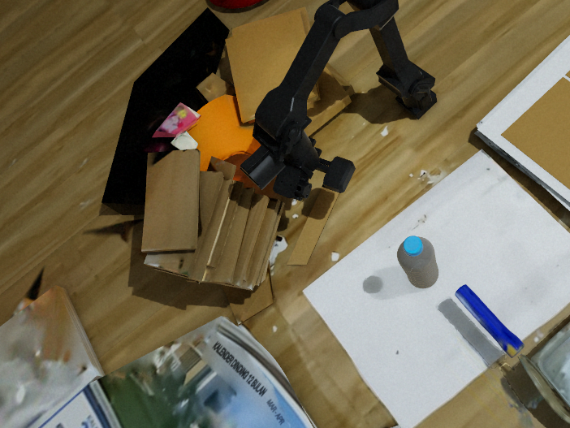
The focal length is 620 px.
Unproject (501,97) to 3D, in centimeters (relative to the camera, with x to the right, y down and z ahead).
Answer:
(45.8, -24.6, 128.5)

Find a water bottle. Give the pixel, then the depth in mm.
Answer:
(424,274), 1071 mm

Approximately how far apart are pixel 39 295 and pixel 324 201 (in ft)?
2.334

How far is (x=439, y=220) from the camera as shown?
123.4cm

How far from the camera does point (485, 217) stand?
3.954 feet

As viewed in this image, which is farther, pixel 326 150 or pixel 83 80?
pixel 83 80

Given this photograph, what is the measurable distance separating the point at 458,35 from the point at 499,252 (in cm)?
51.8

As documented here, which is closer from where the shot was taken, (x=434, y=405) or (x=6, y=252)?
(x=434, y=405)

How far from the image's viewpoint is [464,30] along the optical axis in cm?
137.1

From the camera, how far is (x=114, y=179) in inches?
56.67

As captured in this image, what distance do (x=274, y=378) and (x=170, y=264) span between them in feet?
0.974

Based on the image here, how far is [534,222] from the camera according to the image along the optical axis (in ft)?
3.839

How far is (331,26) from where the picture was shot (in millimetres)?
958

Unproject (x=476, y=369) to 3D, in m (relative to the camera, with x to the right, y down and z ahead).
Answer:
(0.350, 0.284, 1.113)

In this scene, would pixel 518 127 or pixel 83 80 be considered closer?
pixel 518 127

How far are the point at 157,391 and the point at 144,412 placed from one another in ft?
0.161

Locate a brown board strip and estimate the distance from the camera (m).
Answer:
(305, 238), 1.316 m

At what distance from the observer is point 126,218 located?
1489 mm

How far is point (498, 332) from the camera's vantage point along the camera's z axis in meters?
1.033
